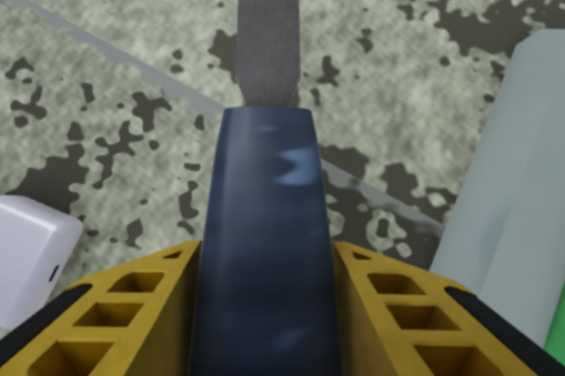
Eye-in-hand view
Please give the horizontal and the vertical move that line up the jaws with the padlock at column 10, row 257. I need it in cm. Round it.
Left by 13 cm and down by 4 cm

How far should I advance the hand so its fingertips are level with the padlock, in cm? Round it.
3 cm

